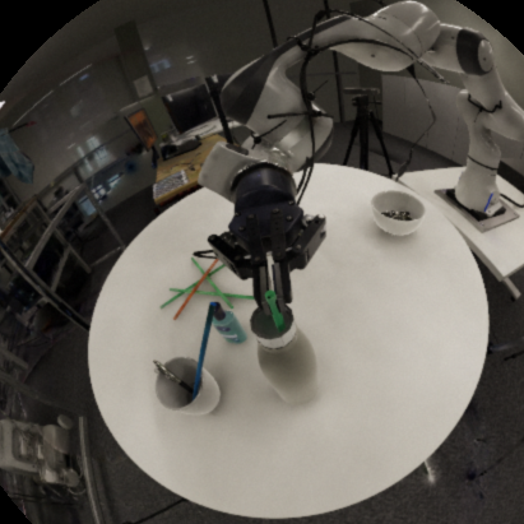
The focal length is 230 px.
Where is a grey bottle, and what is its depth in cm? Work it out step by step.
Location: (298, 363)
Endpoints: (258, 361), (313, 348)
Size in the image = sqrt((313 - 258)^2 + (361 - 348)^2) = 57 px
Real size ≈ 6.1 cm
Distance = focal length * real size / size in the image = 230 * 6.1 / 57 = 24.6 cm
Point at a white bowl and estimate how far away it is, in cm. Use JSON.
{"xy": [390, 202], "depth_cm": 59.7}
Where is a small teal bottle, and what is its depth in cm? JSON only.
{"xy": [231, 332], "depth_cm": 42.1}
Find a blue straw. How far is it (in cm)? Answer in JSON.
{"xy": [195, 386], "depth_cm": 33.4}
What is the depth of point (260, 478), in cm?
29.6
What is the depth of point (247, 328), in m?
0.483
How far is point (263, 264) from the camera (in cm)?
20.4
